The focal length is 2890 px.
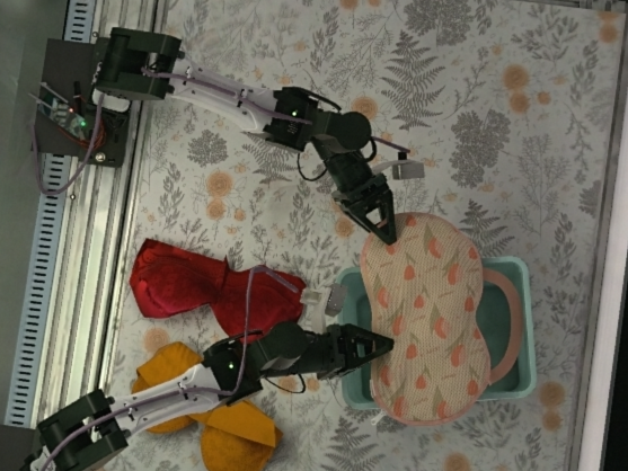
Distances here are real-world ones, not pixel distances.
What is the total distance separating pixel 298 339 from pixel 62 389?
0.52 metres

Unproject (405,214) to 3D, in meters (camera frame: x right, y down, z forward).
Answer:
(0.134, -0.031, 4.245)

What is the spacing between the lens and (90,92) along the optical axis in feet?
14.22

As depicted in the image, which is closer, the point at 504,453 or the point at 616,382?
the point at 504,453

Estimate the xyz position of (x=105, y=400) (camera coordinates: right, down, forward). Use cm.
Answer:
(-28.8, 22.8, 398.5)

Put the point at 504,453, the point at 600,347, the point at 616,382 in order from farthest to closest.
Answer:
the point at 616,382
the point at 504,453
the point at 600,347

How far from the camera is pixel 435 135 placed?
4.46m

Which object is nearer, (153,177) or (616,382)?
(153,177)

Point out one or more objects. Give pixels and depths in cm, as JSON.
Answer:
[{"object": "peach laundry bag", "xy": [452, 357], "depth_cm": 419.0}, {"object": "red bra", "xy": [169, 272], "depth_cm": 439.8}]

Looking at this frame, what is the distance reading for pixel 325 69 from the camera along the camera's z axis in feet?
14.70

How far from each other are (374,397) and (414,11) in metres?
0.65

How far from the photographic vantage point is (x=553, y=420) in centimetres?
437.7

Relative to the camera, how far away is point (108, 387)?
4.45 meters

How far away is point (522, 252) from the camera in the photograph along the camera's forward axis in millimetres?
4419

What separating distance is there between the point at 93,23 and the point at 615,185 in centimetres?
85.4

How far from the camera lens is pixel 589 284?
4.41m

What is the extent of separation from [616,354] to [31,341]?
1.26 m

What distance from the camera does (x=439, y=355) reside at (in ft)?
13.74
